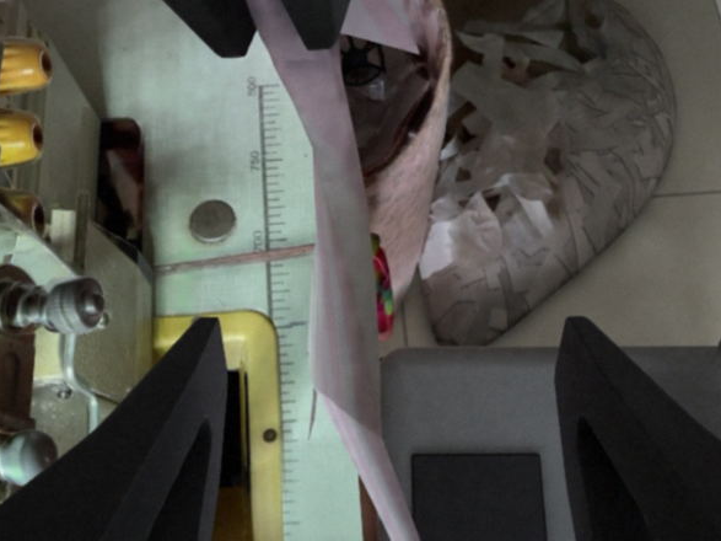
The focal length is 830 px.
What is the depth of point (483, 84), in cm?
125.7
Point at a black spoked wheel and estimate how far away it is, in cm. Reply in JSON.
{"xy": [372, 79], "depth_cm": 75.6}
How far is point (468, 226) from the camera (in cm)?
118.8
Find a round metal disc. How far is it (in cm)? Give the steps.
Pixel: (209, 225)
Edge pixels: (197, 235), (228, 204)
Apparent size = √((228 - 197)² + (235 - 204)²) = 44 px
True size ≈ 2.4 cm
Depth = focal length · true size / apparent size = 830 · 2.4 / 44 = 45.3 cm
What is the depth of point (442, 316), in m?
1.189
